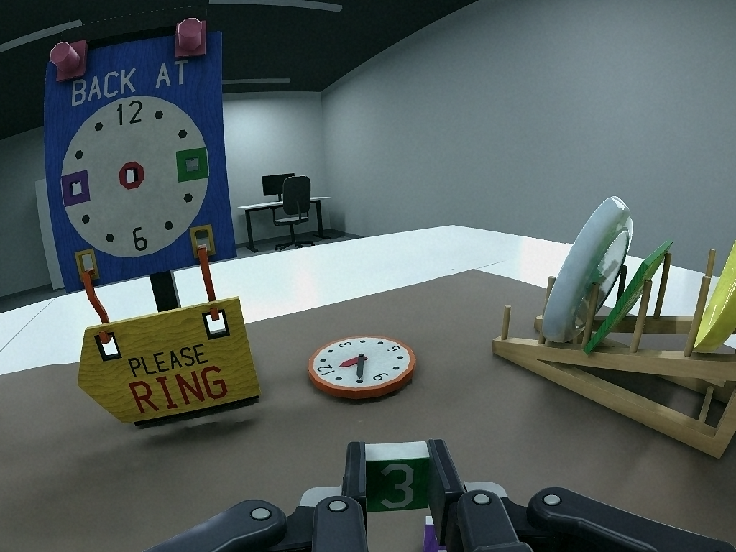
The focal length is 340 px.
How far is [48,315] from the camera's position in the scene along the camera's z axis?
1.990 ft

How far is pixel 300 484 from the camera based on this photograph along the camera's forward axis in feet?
0.753

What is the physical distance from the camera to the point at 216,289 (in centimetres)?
76.2

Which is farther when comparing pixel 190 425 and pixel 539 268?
pixel 539 268

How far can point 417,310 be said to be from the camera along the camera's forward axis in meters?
0.570

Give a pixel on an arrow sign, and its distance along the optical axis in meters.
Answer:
[184, 372], 0.270 meters

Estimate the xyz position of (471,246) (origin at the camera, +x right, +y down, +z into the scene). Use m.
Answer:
(0.337, -0.095, 1.051)

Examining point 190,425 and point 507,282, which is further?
point 507,282

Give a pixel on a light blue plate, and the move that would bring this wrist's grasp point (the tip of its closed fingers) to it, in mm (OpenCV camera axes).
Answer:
[612, 221], offset (222, -121, 144)

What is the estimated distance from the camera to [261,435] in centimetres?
28.6

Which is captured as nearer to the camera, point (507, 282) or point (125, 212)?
point (125, 212)

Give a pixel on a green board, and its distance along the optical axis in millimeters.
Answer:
(638,282), 220 millimeters

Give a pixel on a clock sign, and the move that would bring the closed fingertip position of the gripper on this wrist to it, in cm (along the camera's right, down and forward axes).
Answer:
(123, 128), offset (-20.8, -18.9, 8.9)

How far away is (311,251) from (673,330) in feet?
3.366

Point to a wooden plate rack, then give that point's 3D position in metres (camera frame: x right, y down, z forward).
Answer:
(628,358), at (0.245, 0.077, 0.242)

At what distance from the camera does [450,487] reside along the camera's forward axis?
78 mm

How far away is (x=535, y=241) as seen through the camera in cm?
109.0

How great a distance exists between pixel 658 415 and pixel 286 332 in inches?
19.84

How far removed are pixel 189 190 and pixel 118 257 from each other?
0.084 meters

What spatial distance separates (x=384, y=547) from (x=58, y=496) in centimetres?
29.5

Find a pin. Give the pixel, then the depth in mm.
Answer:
(190, 30), 178 mm

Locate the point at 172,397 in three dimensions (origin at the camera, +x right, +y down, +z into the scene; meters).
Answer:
(-0.187, 0.117, 0.268)

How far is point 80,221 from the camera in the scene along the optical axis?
200 mm
